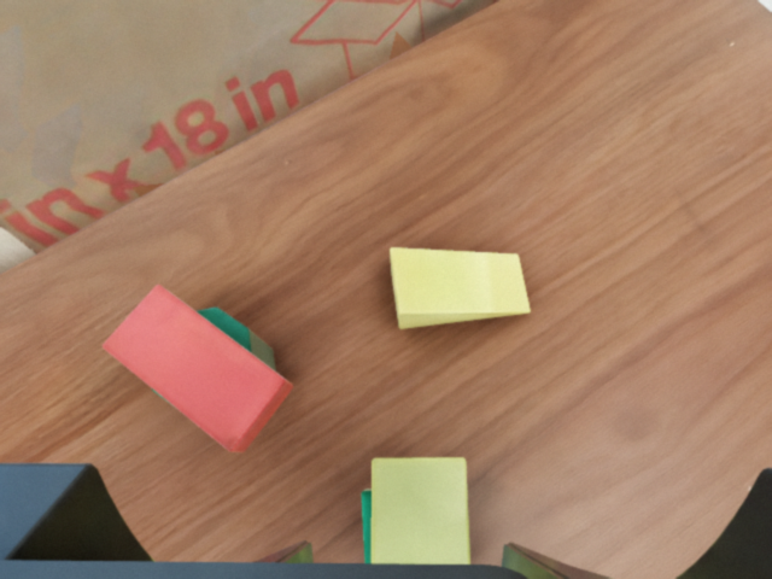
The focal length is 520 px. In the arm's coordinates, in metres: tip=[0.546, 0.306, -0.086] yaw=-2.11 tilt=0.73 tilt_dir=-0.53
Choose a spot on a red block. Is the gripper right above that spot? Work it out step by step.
Red block: at (238, 385)
Spot straight below the gripper: (406, 552)
Error right in the image ≈ -0.055 m
Error up in the image ≈ 0.050 m
Image right, in the arm's axes = (cos(yaw), sin(yaw)) = (cos(-2.11), sin(-2.11)) = (-0.513, -0.858)
Image up, in the arm's axes = (-sin(yaw), cos(yaw)) = (0.858, -0.513)
Move = error right × image right + error up × image up = -0.055 × (-0.513, -0.858) + 0.050 × (0.858, -0.513) = (0.071, 0.022) m
Target = tip + move = (0.546, 0.306) + (0.071, 0.022) = (0.617, 0.328) m
Length of the move = √(0.071² + 0.022²) = 0.074 m
Lined up (within 0.02 m)? 0.074 ≥ 0.02, so no
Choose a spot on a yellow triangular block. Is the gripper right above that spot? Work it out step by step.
Yellow triangular block: at (426, 298)
Spot straight below the gripper: (406, 552)
Error right in the image ≈ 0.009 m
Error up in the image ≈ 0.090 m
Image right, in the arm's axes = (cos(yaw), sin(yaw)) = (cos(-2.11), sin(-2.11)) = (-0.513, -0.858)
Image up, in the arm's axes = (-sin(yaw), cos(yaw)) = (0.858, -0.513)
Move = error right × image right + error up × image up = 0.009 × (-0.513, -0.858) + 0.090 × (0.858, -0.513) = (0.073, -0.054) m
Target = tip + move = (0.546, 0.306) + (0.073, -0.054) = (0.619, 0.252) m
Length of the move = √(0.073² + (-0.054)²) = 0.091 m
Lined up (within 0.02 m)? 0.091 ≥ 0.02, so no
